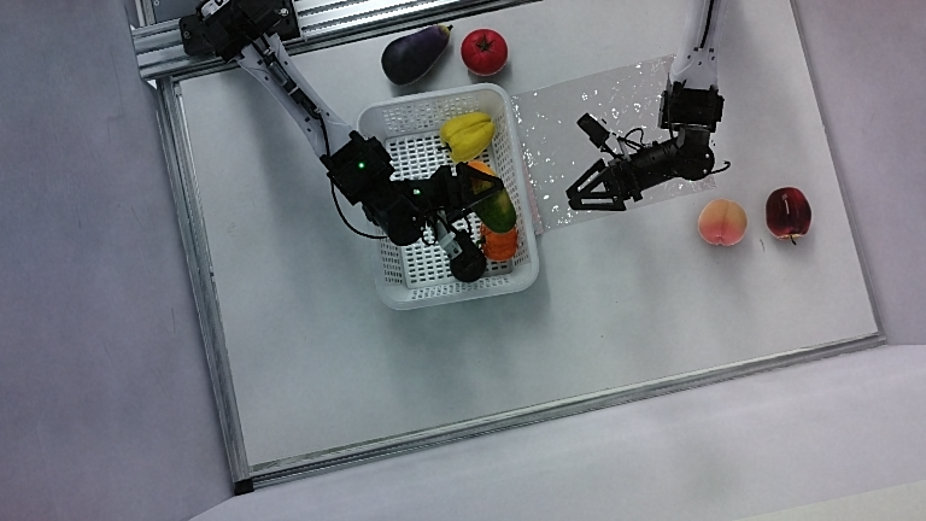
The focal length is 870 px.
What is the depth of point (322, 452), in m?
2.100
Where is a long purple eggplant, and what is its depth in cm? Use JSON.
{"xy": [426, 46], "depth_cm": 149.5}
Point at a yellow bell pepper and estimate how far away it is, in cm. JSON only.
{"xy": [462, 132], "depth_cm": 146.1}
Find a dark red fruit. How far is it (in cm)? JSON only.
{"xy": [783, 206], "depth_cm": 143.7}
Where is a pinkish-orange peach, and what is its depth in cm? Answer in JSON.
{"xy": [727, 215], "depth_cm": 142.9}
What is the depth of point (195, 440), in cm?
138.3
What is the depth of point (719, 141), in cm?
152.2
